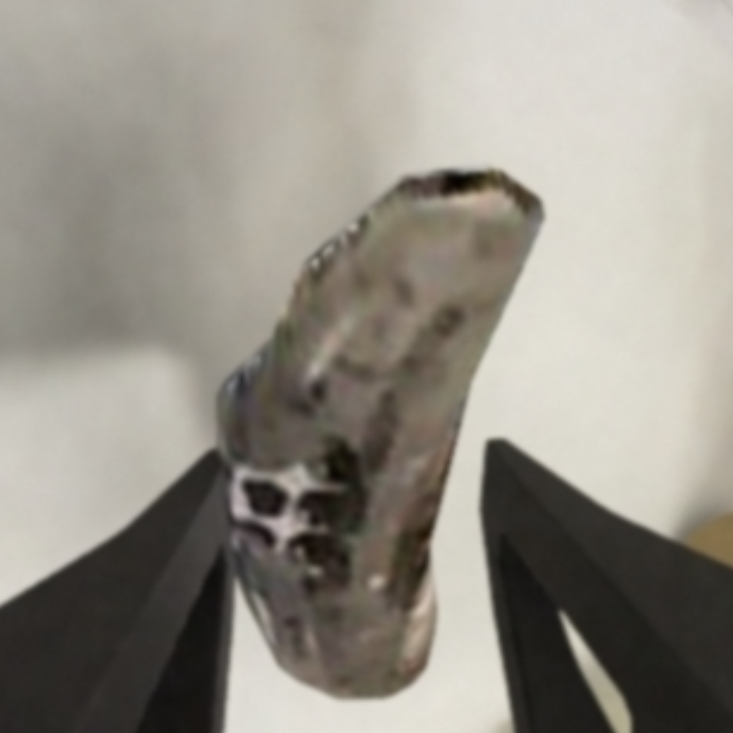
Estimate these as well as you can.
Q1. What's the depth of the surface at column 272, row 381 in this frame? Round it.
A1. Around 11 centimeters

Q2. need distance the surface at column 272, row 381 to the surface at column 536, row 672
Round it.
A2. Around 5 centimeters

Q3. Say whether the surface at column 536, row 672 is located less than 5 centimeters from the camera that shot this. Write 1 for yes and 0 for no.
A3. 0

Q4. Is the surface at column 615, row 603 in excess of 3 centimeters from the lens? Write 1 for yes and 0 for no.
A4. 1

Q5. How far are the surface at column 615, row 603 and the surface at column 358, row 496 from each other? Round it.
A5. Around 5 centimeters

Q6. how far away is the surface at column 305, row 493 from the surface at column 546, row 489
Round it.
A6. Around 3 centimeters

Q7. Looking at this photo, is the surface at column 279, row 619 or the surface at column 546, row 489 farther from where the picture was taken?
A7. The surface at column 279, row 619

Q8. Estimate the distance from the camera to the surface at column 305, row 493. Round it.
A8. Around 11 centimeters

